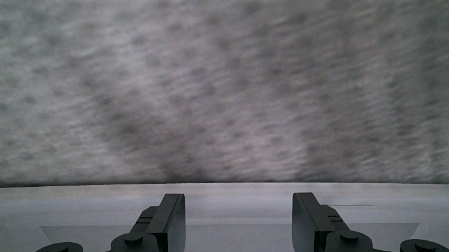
What left-right and up-down translation of the end effector aligns it with the point at 47,173, leaving depth alone (centimetres)?
Answer:
7.8 to the left / 1.4 up
fingertips—the point at 158,163 distance (centimetres)?
Answer:
3.9
How far off are the gripper fingertips from the point at 97,160 (centimetres)?
Answer:
6.1
Give me the range from the camera to the point at 47,173. Measure in centimetres.
Answer:
16.2
